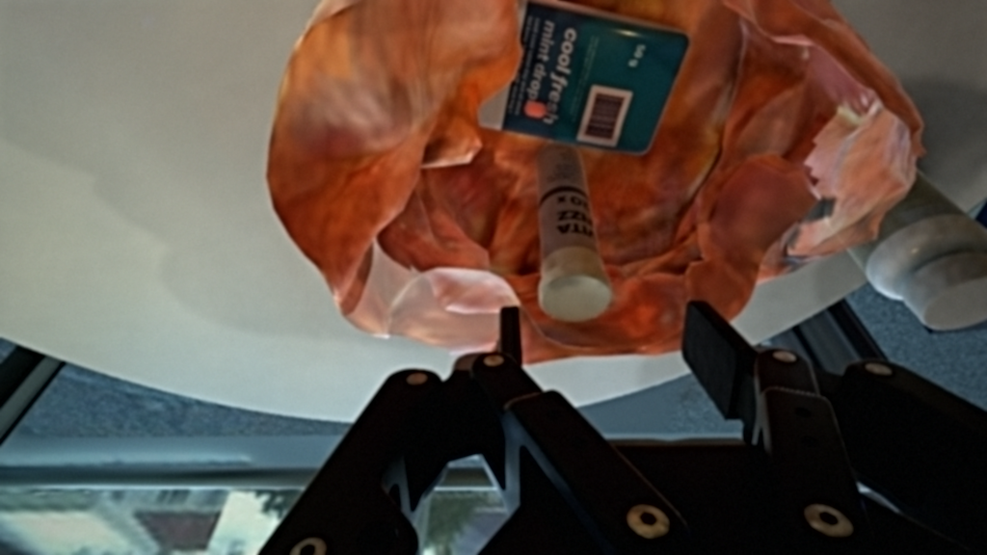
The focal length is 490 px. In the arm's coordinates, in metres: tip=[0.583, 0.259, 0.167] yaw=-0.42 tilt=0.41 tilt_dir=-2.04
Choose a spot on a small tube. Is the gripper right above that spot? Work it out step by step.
Small tube: at (564, 193)
Going straight down, the gripper lands at: (564, 121)
Gap right in the picture ~ -0.004 m
Gap up in the picture ~ -0.011 m
Picture right, in the arm's axes = (cos(yaw), sin(yaw)) = (cos(-0.42), sin(-0.42)) = (0.913, -0.408)
Picture up, in the arm's axes = (-sin(yaw), cos(yaw)) = (0.408, 0.913)
Move = gap right * picture right + gap up * picture up = -0.004 * (0.913, -0.408) + (-0.011) * (0.408, 0.913) = (-0.008, -0.008) m
Goal = tip + move = (0.583, 0.259) + (-0.008, -0.008) = (0.575, 0.251) m
Distance to move = sqrt((-0.008)**2 + (-0.008)**2) = 0.011 m
Lined up (within 0.02 m)? 0.011 < 0.02, so yes
